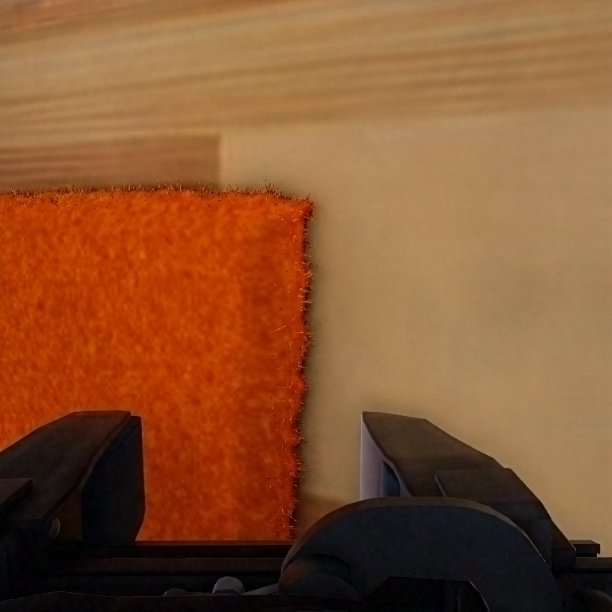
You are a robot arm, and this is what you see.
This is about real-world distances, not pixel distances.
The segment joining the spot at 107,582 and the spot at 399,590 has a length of 4 centimetres.
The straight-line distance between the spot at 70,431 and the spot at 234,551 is 4 centimetres.
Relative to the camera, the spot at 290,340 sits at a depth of 15 centimetres.
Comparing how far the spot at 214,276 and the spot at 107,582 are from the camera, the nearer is the spot at 107,582.
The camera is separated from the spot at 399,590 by 8 centimetres.
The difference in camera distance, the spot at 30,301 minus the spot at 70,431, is 7 centimetres.
